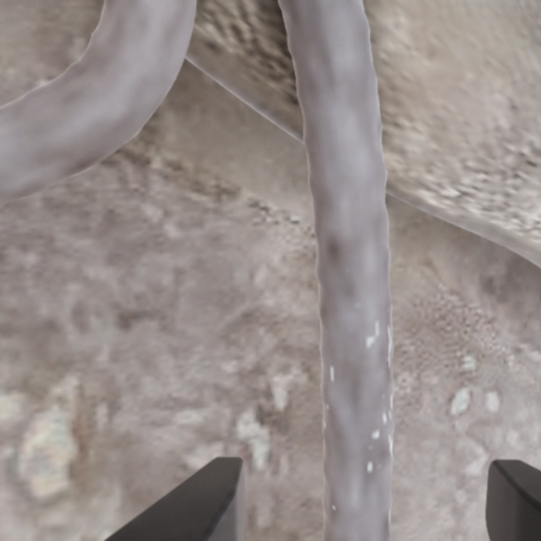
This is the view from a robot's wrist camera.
Query: Give the sideways, vertical and forward/back distances from the fingertips to the surface at 294,116.
[A] left: 1.0 cm / up: 5.3 cm / forward: 2.4 cm
[B] left: 1.0 cm / down: 5.3 cm / forward: 2.4 cm
Result: A
Query: What's the remaining forward stroke to the surface at 518,237?
[A] 10.9 cm
[B] 18.3 cm
[C] 6.5 cm
[D] 3.9 cm
Result: D
Query: Report the horizontal and vertical correction that brings the gripper in line with the surface at 518,237.
[A] left: 3.1 cm / up: 3.1 cm
[B] right: 3.1 cm / up: 3.1 cm
[C] right: 3.1 cm / down: 3.1 cm
[D] left: 3.1 cm / down: 3.1 cm
Result: B
